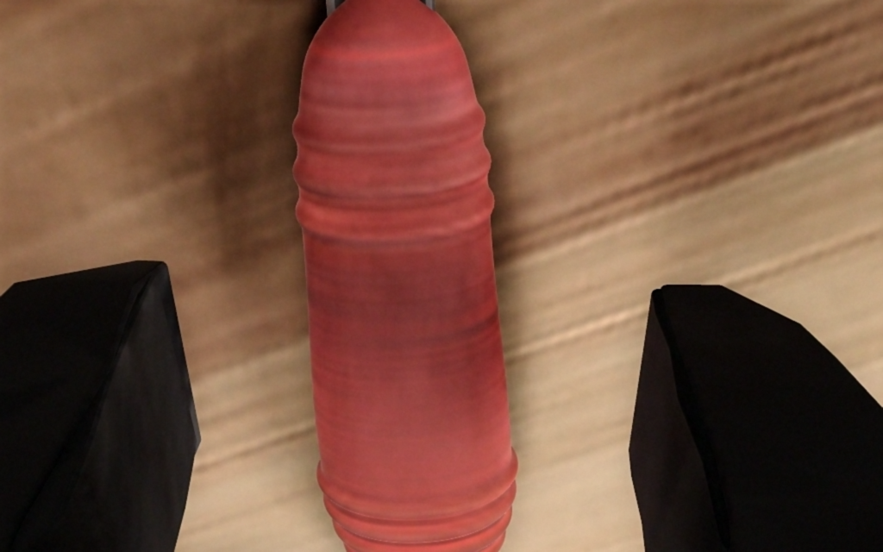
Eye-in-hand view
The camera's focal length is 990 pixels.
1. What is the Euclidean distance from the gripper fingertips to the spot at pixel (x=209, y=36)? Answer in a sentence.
Measured from the fingertips, the spot at pixel (x=209, y=36) is 3.7 centimeters away.
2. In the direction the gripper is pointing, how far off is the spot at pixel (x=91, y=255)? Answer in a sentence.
For the fingertips to be even with the spot at pixel (x=91, y=255), the arm must advance 1.7 centimeters.
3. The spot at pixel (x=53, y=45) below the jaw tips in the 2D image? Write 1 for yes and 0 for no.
0.
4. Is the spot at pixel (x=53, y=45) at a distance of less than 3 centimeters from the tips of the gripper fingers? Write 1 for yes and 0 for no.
0
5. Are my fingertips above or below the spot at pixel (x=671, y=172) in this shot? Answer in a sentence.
In the shot, the fingertips are below the spot at pixel (x=671, y=172).
